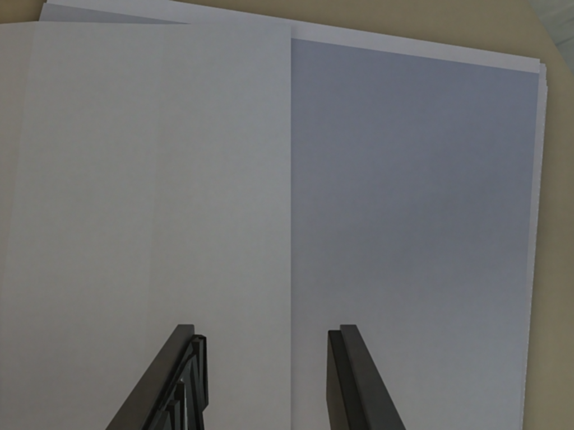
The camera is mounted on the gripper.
claw alignment to the point at (444, 265): Right by 6 centimetres / up by 1 centimetre
the point at (444, 265) distance along gripper axis: 5 centimetres
Cam-frame gripper up/down to face the point at (119, 241): Up
distance, fingertips to the point at (99, 318): 8 centimetres
